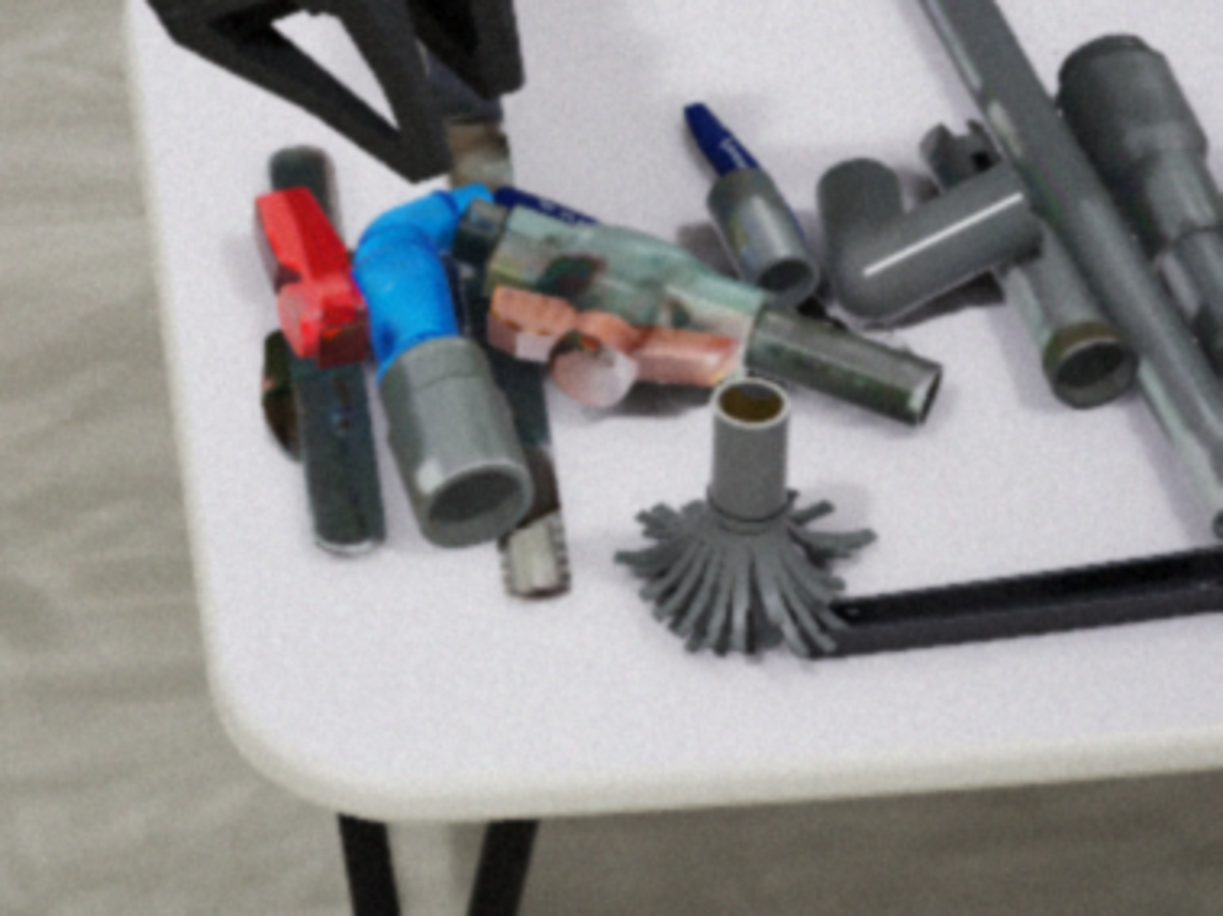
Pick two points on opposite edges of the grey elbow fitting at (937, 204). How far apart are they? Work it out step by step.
Real size ~ 6.2 cm
Endpoints: (826, 260), (1011, 167)
Apparent size = sqrt((1011 - 826)**2 + (260 - 167)**2) = 207 px
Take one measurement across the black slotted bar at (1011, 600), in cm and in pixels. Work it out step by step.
Real size ~ 1.7 cm
Endpoints: (1008, 577), (1016, 638)
Apparent size = sqrt((1016 - 1008)**2 + (638 - 577)**2) = 62 px
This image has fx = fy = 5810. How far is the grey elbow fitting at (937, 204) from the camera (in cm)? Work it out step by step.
Distance = focal length * real size / apparent size = 5810 * 6.2 / 207 = 174.0 cm
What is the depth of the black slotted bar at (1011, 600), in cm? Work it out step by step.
Distance = focal length * real size / apparent size = 5810 * 1.7 / 62 = 159.3 cm
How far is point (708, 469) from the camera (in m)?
1.682
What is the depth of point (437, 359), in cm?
166.9
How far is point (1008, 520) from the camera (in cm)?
166.9
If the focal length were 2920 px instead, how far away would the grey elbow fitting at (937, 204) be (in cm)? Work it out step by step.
Distance = focal length * real size / apparent size = 2920 * 6.2 / 207 = 87.5 cm
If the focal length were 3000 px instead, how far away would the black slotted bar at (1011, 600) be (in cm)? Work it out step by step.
Distance = focal length * real size / apparent size = 3000 * 1.7 / 62 = 82.3 cm
